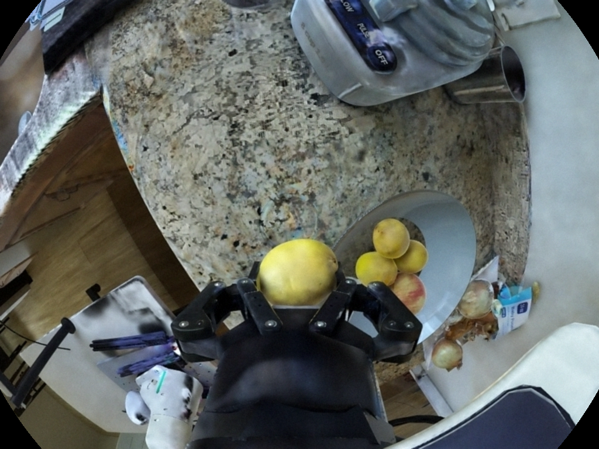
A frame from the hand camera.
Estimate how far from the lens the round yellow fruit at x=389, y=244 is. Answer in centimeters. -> 31.4 cm
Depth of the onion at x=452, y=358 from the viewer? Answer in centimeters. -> 43.1 cm
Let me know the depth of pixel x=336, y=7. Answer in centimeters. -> 15.7 cm
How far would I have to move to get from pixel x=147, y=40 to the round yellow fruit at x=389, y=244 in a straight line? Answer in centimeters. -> 47.8 cm
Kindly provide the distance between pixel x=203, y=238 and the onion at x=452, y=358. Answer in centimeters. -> 61.7 cm
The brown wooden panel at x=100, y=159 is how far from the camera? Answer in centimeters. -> 57.3 cm
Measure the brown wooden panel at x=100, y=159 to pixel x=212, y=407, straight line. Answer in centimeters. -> 86.8 cm
